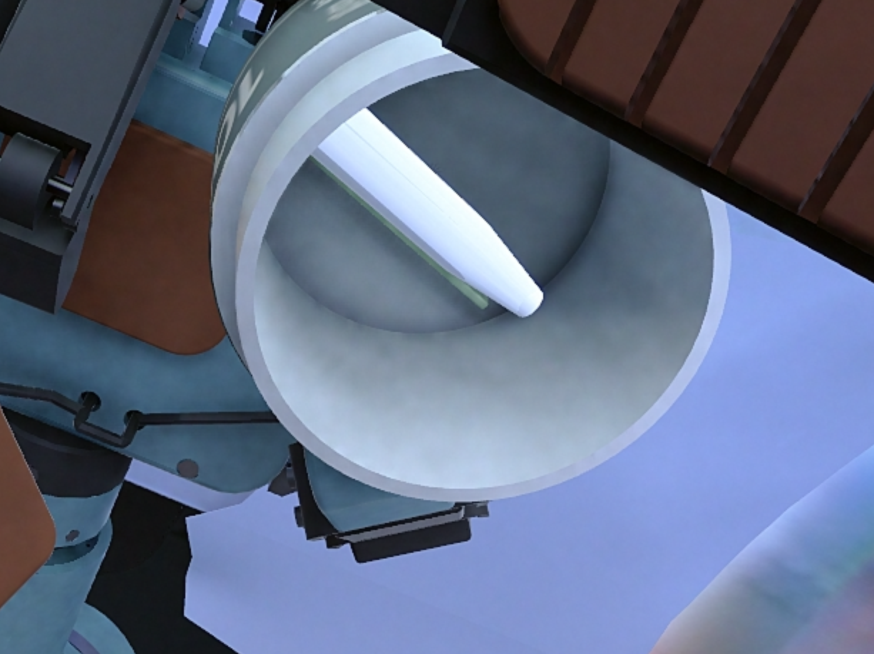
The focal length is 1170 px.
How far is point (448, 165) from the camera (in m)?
0.17
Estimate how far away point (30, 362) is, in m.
0.26
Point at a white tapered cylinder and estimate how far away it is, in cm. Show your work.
Pixel: (458, 254)
Edge pixels: (409, 246), (457, 195)
Apparent span = √((457 - 409)² + (246 - 195)²) = 70 px
Physical span ≈ 1.0 cm
Depth = focal length · physical span / apparent span = 1170 · 1.0 / 70 = 16.7 cm
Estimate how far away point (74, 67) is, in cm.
18.0
